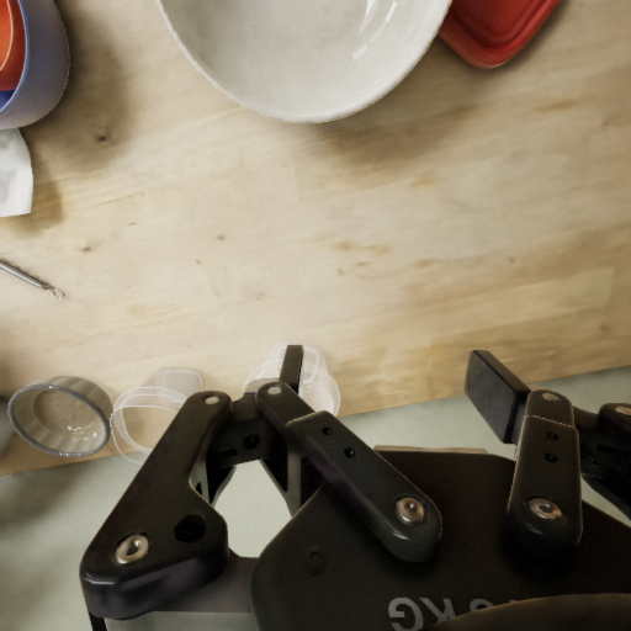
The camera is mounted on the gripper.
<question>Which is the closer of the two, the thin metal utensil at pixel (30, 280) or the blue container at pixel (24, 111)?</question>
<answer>The blue container</answer>
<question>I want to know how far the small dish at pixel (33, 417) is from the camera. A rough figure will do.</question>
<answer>Roughly 34 cm</answer>
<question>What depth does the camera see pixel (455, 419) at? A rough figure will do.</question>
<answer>Roughly 32 cm</answer>
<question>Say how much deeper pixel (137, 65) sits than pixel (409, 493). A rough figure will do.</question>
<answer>Roughly 15 cm</answer>
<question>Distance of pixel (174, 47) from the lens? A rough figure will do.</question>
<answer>Roughly 22 cm</answer>
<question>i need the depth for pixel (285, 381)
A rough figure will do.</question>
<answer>Roughly 12 cm</answer>
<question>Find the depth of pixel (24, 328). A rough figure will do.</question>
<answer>Roughly 31 cm</answer>
